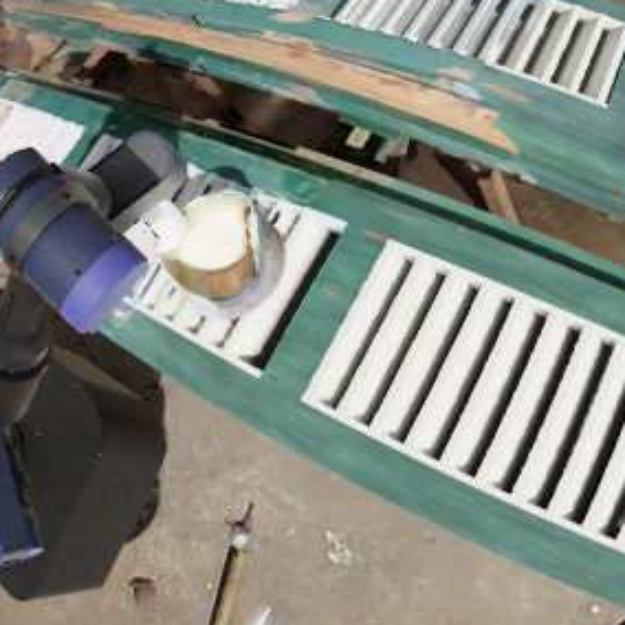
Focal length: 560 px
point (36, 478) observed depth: 120.1 centimeters
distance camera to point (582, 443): 53.5 centimeters
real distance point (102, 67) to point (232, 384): 183.5 centimeters
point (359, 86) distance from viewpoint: 86.2 centimeters
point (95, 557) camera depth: 129.0 centimeters
